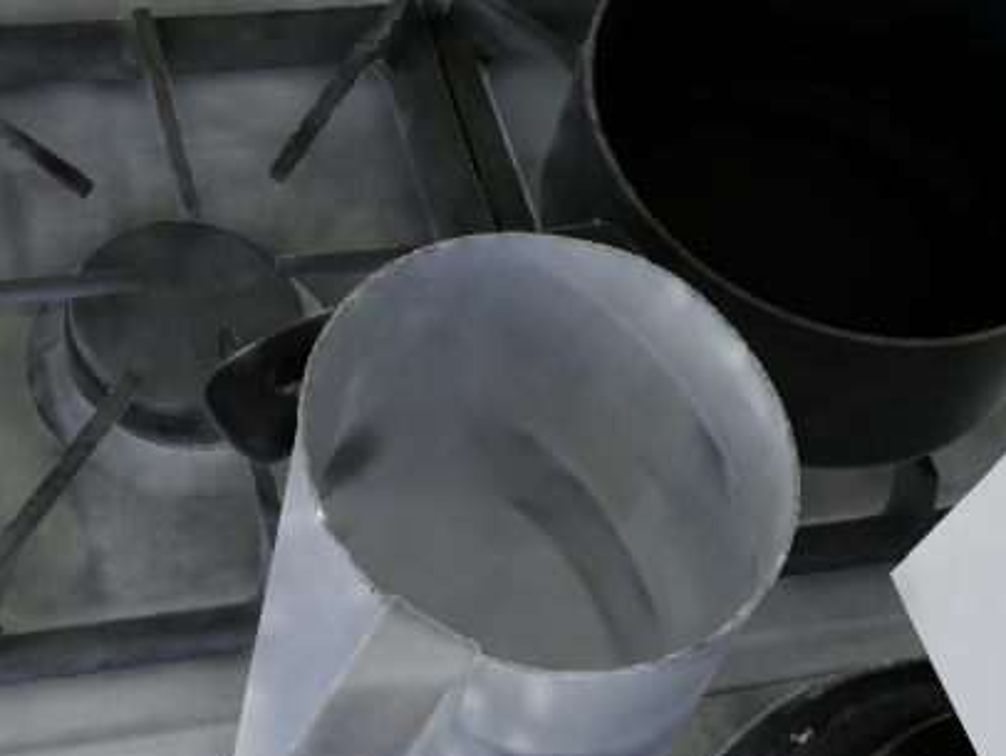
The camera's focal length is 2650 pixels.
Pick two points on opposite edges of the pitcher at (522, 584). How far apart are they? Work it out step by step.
Actual size ≈ 11.9 cm
Endpoints: (277, 540), (742, 624)
Size in pixels = √((742 - 277)² + (624 - 540)²) = 473 px
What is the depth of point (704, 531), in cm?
71.9
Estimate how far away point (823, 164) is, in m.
0.962
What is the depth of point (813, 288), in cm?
92.9
